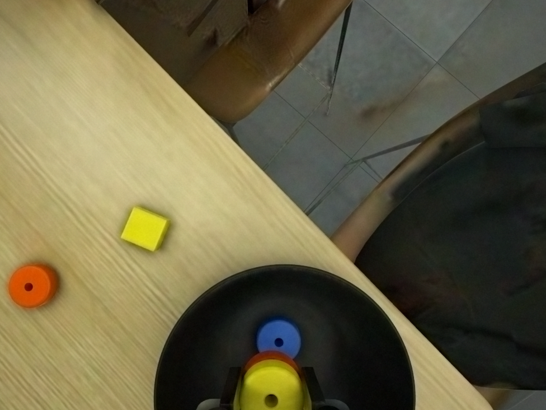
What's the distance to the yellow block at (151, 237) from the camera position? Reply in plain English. In camera coordinates, the yellow block at (151, 237) has a depth of 23.8 centimeters.
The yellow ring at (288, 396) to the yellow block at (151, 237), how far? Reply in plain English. The distance of the yellow ring at (288, 396) from the yellow block at (151, 237) is about 16.2 centimeters.
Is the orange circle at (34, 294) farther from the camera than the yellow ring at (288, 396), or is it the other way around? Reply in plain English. Comparing the yellow ring at (288, 396) and the orange circle at (34, 294), the more distant object is the orange circle.
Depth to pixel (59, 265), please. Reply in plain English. The range from the camera to pixel (59, 265) is 24.8 centimeters.
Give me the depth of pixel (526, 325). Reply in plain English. From the viewpoint of this photo, pixel (526, 325) is 39.3 centimeters away.
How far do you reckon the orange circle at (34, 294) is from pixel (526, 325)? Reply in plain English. The orange circle at (34, 294) and pixel (526, 325) sit about 58.9 centimeters from each other.
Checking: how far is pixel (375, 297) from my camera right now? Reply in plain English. The depth of pixel (375, 297) is 24.9 centimeters.
